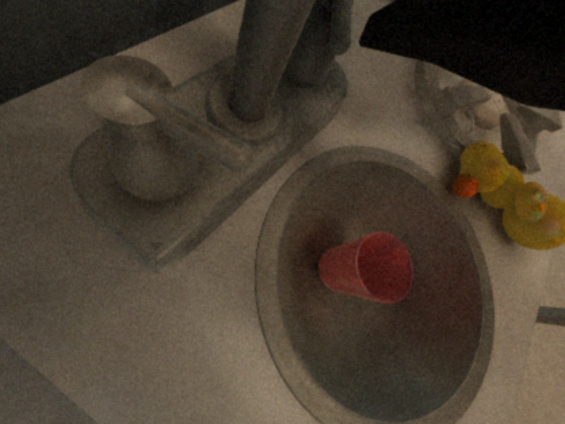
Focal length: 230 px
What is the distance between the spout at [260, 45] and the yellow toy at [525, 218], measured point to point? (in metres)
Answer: 0.195
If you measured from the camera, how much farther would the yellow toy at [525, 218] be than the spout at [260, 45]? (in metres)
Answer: 0.085
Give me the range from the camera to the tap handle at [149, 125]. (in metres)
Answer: 0.056
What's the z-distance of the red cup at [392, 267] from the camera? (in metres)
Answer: 0.158
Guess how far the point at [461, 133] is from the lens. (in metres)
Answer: 0.178
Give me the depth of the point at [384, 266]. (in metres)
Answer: 0.164
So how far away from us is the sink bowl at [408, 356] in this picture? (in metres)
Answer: 0.155
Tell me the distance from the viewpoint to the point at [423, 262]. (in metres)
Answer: 0.184
